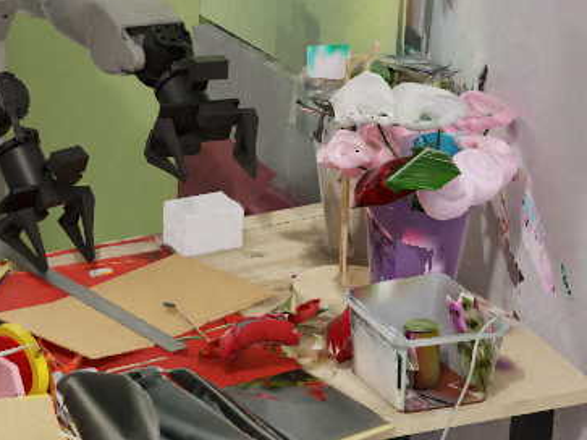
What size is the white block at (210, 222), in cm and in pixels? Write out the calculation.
Physical span ≈ 10.2 cm
Endpoints: (163, 230), (243, 217)
Span in pixels = sqrt((243 - 163)^2 + (230 - 217)^2) = 81 px
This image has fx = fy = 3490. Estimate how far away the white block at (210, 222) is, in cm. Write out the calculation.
Depth = focal length * physical span / span in pixels = 3490 * 10.2 / 81 = 439.5 cm
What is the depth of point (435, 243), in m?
4.025
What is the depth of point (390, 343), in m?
3.894
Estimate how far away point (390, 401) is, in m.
3.925
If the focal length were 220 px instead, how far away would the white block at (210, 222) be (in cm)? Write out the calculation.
Depth = focal length * physical span / span in pixels = 220 * 10.2 / 81 = 27.7 cm
